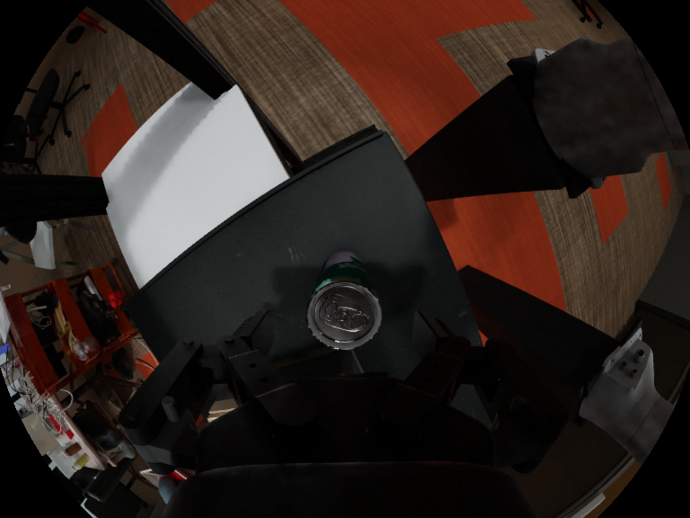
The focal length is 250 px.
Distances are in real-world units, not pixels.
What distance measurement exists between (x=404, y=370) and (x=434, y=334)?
24.5 cm

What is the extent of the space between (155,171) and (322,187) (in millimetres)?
249

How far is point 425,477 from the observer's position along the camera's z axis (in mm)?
21

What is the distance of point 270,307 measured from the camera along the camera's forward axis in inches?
11.86

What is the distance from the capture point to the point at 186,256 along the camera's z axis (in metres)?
0.289

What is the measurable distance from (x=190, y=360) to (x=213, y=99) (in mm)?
330

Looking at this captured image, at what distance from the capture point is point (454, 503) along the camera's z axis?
16 millimetres

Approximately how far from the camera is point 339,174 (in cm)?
27.3

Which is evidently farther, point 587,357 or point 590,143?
point 587,357

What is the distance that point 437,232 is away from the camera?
28.5 centimetres

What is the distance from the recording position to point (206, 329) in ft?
1.011

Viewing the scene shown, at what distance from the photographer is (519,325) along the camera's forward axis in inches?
20.19

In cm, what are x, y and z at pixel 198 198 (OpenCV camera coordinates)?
(-19.1, -7.9, 27.9)

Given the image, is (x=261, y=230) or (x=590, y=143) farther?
(x=261, y=230)

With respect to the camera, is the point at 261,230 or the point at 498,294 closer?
the point at 261,230

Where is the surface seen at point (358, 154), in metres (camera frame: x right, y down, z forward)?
(0.016, -0.120, 0.269)

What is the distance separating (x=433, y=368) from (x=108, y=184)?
49.7 cm
